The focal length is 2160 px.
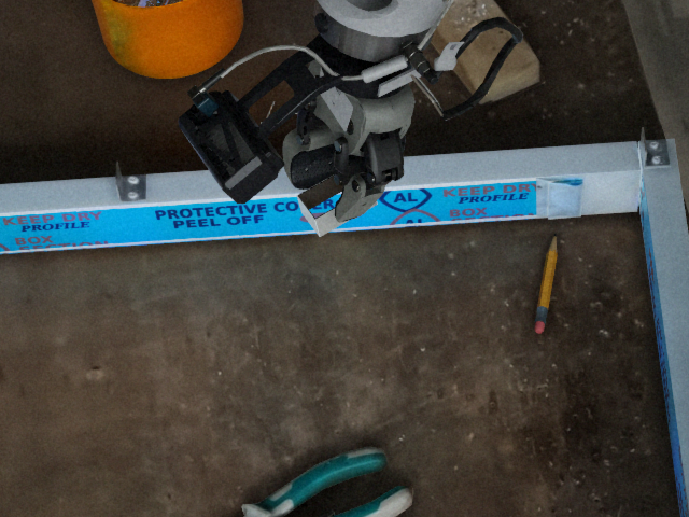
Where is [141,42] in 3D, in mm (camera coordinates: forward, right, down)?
(1612, -151, -161)

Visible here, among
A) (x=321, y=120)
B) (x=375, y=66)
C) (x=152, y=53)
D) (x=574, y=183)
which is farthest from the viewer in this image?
(x=152, y=53)

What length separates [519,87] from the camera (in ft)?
5.296

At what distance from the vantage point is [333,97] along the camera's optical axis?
1.364 metres

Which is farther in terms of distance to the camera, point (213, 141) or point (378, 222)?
point (378, 222)

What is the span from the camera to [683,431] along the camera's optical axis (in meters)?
1.388

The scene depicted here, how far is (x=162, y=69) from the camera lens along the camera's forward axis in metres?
1.635

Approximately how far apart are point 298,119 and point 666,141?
11.12 inches

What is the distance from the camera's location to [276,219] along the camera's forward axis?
1.539 m

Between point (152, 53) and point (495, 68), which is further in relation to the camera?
point (152, 53)

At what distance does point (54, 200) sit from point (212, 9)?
7.68 inches

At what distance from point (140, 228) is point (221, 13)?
18.5 centimetres

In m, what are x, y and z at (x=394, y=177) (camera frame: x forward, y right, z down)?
(1.368, 0.032, -0.052)

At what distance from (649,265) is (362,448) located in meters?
0.244

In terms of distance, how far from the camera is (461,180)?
4.961 ft

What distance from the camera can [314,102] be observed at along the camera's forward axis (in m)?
1.383

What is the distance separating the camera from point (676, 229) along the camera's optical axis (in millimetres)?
1478

